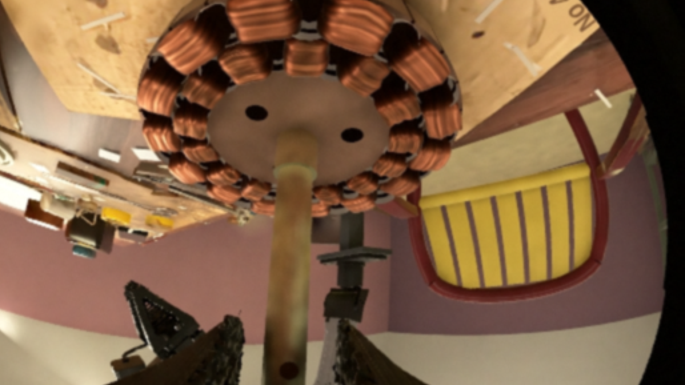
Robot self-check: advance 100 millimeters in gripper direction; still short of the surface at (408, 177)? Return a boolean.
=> False
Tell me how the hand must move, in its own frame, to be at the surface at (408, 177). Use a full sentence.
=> The fingertips will meet the surface at (408, 177) after a gripper-frame move of 54 millimeters to the right, 39 millimeters up and 59 millimeters forward.
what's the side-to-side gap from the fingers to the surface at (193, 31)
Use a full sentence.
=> Centering the tool tip on the surface at (193, 31) calls for a sideways translation of 26 millimeters to the left.
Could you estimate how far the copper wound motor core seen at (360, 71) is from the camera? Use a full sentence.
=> In this image, the depth of the copper wound motor core seen at (360, 71) is roughly 85 millimeters.
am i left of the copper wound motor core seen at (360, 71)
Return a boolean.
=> True
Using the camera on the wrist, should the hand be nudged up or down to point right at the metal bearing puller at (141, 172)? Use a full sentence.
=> Going by the hand-eye camera, the hand must shift toward the metal bearing puller up.
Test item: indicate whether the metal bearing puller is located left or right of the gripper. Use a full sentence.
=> Aligning the TCP with the metal bearing puller requires a shift to the left.
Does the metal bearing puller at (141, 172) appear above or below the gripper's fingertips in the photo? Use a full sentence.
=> The metal bearing puller at (141, 172) appears above the gripper's fingertips in the photo.
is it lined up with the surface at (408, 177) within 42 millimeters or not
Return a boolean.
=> False
